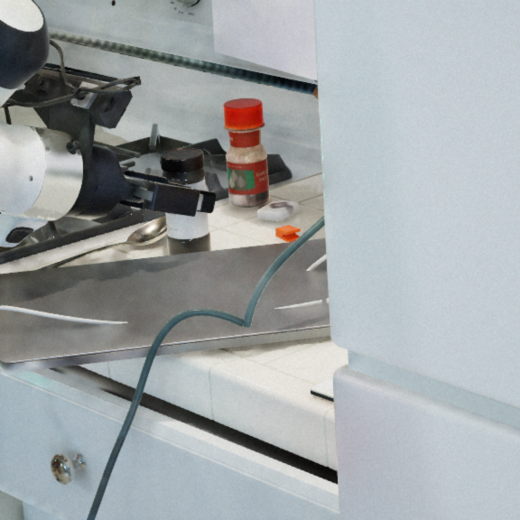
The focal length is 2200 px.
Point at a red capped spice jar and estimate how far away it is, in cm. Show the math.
Location: (244, 152)
Endpoints: (244, 129), (250, 207)
Size in the image = √((250 - 244)² + (207 - 129)²) = 78 px
Physical size ≈ 8.9 cm
Depth = focal length × physical size / size in the image = 2200 × 8.9 / 78 = 251.0 cm
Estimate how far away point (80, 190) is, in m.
2.14
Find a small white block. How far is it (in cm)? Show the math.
Location: (283, 212)
Endpoints: (259, 208), (296, 212)
Size in the image = √((296 - 259)² + (212 - 208)²) = 37 px
Physical size ≈ 4.2 cm
Depth = focal length × physical size / size in the image = 2200 × 4.2 / 37 = 249.7 cm
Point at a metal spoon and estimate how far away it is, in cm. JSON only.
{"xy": [153, 234], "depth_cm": 232.8}
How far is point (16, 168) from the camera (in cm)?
206.4
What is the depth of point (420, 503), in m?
1.46
